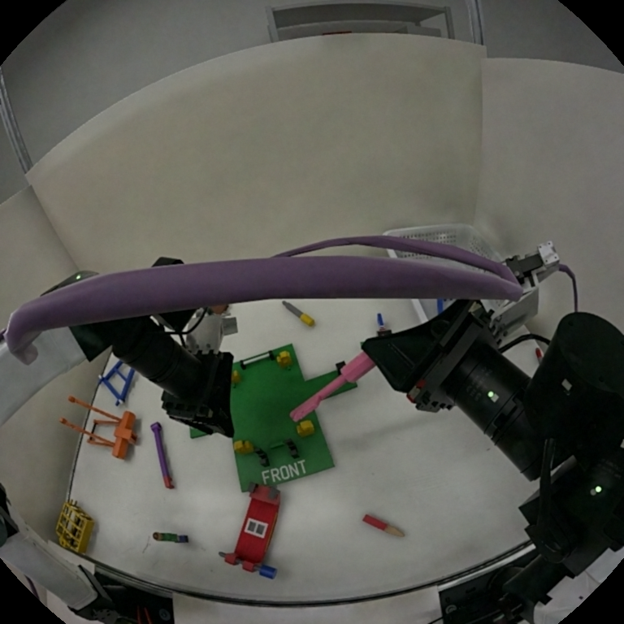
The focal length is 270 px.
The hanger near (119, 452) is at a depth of 0.410 m.
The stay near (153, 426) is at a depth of 0.463 m.
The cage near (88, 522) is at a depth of 0.294 m.
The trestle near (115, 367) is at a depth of 0.600 m.
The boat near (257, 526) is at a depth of 0.315 m.
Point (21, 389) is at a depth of 0.119 m.
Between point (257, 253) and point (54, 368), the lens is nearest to point (54, 368).
